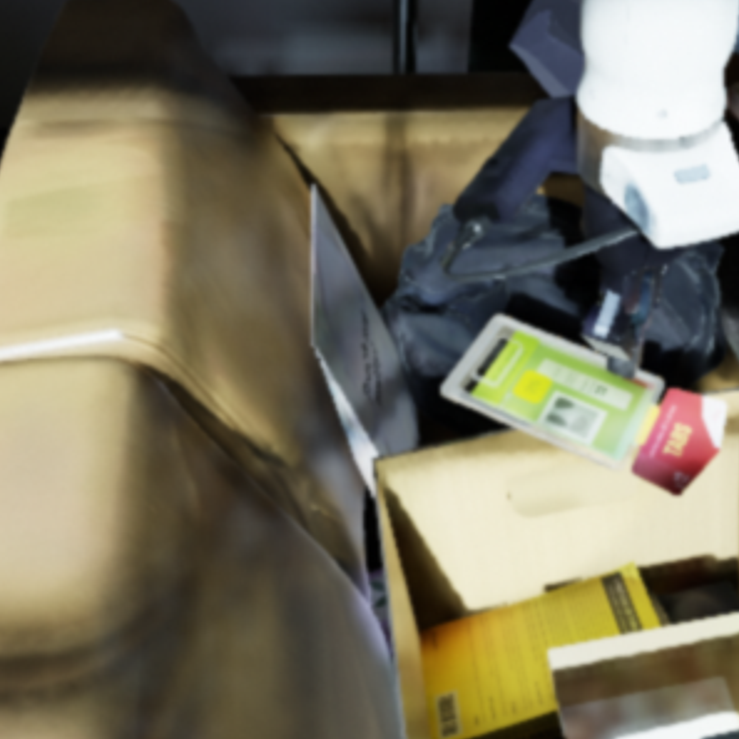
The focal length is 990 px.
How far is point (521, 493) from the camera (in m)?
0.808
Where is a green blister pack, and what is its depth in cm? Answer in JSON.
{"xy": [583, 389], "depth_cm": 72.0}
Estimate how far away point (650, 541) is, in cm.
88.5
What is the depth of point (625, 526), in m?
0.870
